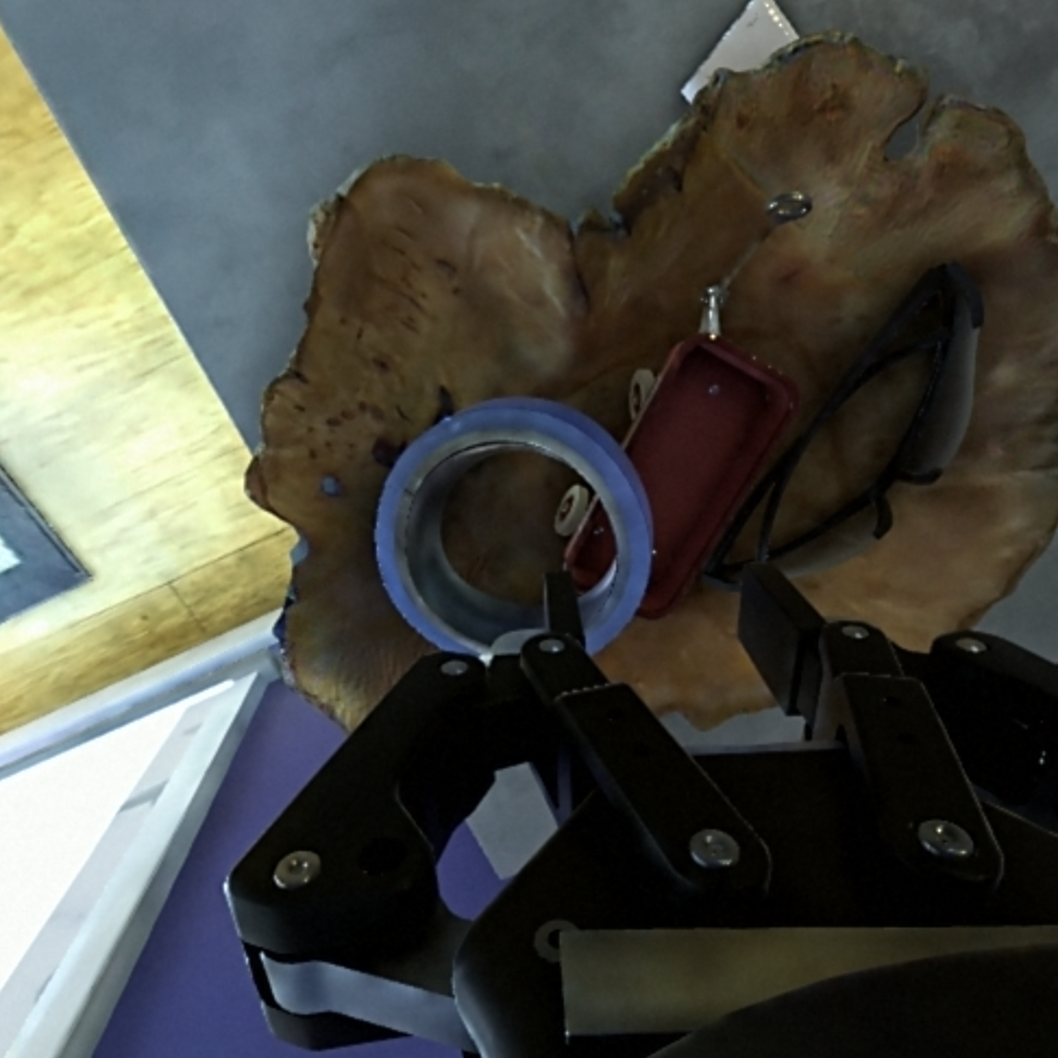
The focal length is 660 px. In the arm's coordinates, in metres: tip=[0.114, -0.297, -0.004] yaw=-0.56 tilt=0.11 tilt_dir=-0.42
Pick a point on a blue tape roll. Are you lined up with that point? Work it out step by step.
Blue tape roll: pixel (401, 536)
Where the gripper would land: (595, 517)
Error right in the image ≈ -0.069 m
Error up in the image ≈ -0.001 m
Image right, in the arm's axes = (cos(yaw), sin(yaw)) = (cos(-0.56), sin(-0.56)) = (0.847, -0.531)
Image up, in the arm's axes = (-sin(yaw), cos(yaw)) = (0.531, 0.847)
Move = error right * image right + error up * image up = -0.069 * (0.847, -0.531) + (-0.001) * (0.531, 0.847) = (-0.059, 0.036) m
Target = tip + move = (0.114, -0.297) + (-0.059, 0.036) = (0.055, -0.261) m
Length of the move = sqrt((-0.059)^2 + 0.036^2) = 0.069 m
Lined up (within 0.02 m)? 0.069 >= 0.02, so no
